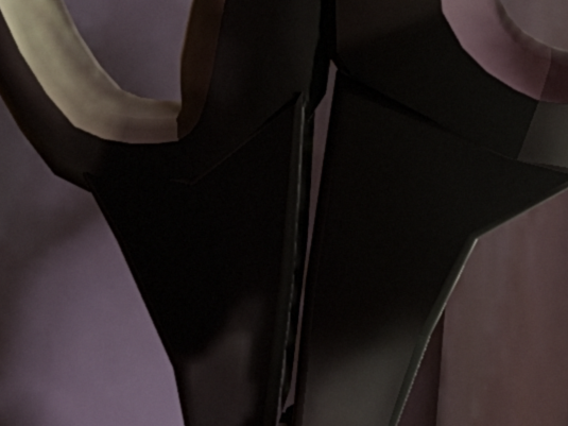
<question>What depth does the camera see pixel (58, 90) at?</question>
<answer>~8.3 centimeters.</answer>
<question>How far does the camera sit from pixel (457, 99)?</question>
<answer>~7.7 centimeters.</answer>
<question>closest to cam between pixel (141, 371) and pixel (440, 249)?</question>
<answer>Pixel (440, 249).</answer>
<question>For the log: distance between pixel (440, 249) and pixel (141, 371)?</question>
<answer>~18.9 centimeters.</answer>
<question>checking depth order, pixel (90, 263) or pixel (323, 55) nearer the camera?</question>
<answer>Pixel (323, 55).</answer>
